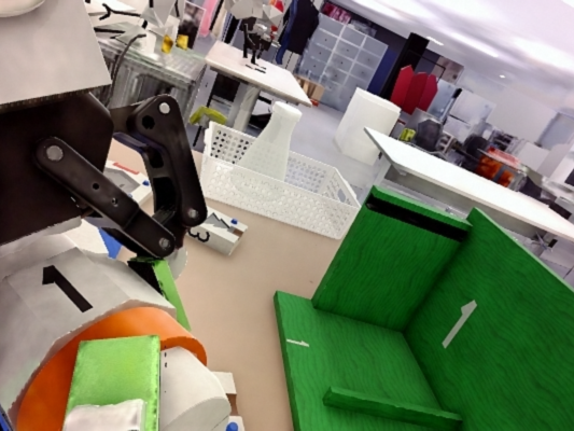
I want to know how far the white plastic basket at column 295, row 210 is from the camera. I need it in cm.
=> 75 cm
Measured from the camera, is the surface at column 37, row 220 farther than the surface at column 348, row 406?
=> Nope
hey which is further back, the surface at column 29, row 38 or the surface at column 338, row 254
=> The surface at column 338, row 254
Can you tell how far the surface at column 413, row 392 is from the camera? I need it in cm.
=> 48 cm
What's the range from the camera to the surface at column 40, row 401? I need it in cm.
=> 14 cm
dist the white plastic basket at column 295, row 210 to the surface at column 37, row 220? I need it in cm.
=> 61 cm
